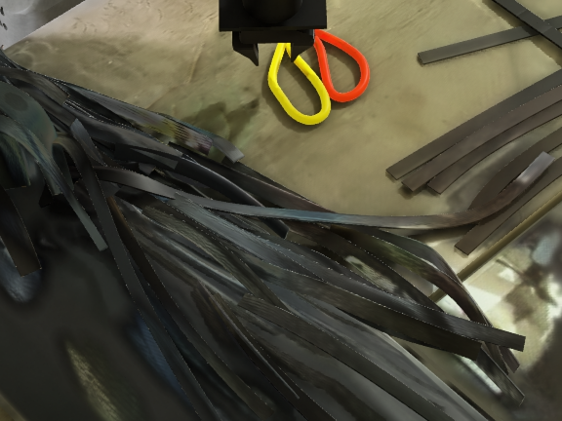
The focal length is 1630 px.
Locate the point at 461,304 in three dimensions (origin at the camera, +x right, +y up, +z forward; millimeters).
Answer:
(163, -85, 1469)

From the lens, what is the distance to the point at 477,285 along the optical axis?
1514 millimetres

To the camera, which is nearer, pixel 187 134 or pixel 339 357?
pixel 339 357

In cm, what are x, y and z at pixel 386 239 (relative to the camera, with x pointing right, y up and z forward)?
(9.8, -2.7, 151.5)

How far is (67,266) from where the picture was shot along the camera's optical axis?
1.38m

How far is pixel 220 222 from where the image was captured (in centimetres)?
141.8

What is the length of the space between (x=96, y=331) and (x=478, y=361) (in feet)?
1.08

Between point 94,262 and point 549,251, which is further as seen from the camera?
point 549,251

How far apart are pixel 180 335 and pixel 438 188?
349mm

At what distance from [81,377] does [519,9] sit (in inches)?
25.89

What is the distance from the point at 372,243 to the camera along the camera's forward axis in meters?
1.51

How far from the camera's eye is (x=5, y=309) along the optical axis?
137.2cm

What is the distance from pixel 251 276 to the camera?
1.37m

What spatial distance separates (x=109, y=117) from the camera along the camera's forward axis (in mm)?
1615

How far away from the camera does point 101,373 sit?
1337 mm

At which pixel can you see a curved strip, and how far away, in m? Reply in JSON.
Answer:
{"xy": [133, 177], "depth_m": 1.427}

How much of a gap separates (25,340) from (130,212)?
0.490 ft
